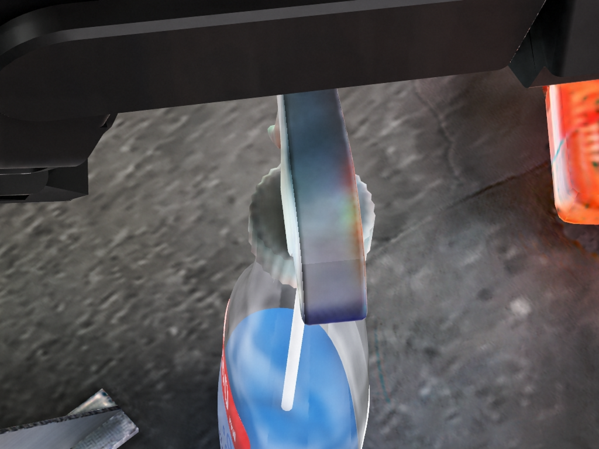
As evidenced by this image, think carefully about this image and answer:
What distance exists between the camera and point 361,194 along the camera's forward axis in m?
0.697

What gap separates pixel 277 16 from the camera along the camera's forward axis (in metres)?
0.577

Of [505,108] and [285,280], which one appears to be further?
[505,108]

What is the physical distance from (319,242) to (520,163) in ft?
1.086

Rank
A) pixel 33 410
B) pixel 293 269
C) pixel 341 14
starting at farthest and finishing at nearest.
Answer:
pixel 33 410, pixel 293 269, pixel 341 14

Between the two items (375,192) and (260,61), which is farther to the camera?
(375,192)

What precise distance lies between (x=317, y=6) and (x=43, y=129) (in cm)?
9.0

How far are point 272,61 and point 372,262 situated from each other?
358 millimetres

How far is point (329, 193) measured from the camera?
2.161 feet

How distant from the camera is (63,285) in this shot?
3.070 feet

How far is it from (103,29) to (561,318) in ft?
1.361

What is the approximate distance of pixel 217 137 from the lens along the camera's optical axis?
3.193ft

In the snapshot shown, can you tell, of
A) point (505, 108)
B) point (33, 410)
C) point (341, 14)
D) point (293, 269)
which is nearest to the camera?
point (341, 14)

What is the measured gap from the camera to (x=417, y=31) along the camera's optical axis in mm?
602

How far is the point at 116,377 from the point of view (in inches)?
36.10

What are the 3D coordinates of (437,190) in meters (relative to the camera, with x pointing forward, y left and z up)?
(0.965, -0.058, 0.014)

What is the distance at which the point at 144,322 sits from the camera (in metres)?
0.929

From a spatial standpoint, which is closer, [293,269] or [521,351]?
[293,269]

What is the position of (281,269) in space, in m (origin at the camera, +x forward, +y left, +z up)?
(0.694, 0.006, -0.014)

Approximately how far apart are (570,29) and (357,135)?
0.368 meters

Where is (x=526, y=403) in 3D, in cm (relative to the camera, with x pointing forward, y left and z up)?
(92.0, -9.0, -7.1)

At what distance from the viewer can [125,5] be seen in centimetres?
56.7

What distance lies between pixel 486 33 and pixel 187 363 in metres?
0.339
